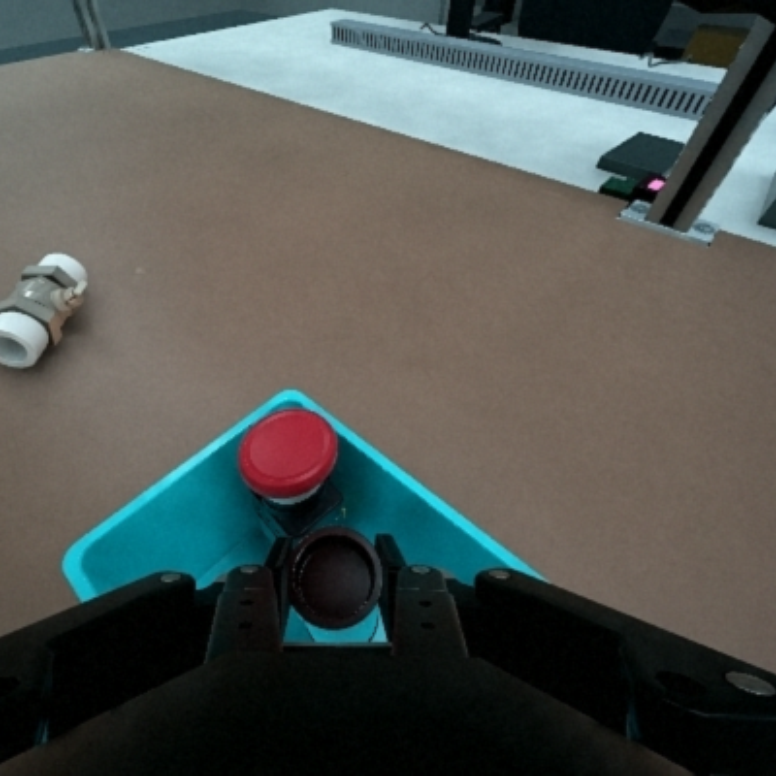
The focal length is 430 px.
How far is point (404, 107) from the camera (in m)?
0.714
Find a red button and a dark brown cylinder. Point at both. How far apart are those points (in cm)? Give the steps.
Red button: pixel (301, 454), depth ≈ 15.6 cm
Dark brown cylinder: pixel (346, 561), depth ≈ 14.6 cm
Offset in the image plane ≈ 3.8 cm
Depth offset = 15.6 - 14.6 = 1.0 cm
Distance = √(offset in the image plane² + depth offset²) = √(3.8² + 1.0²) = 3.9 cm
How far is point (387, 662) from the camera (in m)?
0.028
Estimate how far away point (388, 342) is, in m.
0.326
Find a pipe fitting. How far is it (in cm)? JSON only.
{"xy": [26, 311], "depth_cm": 29.4}
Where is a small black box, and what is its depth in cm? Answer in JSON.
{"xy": [650, 185], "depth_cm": 46.9}
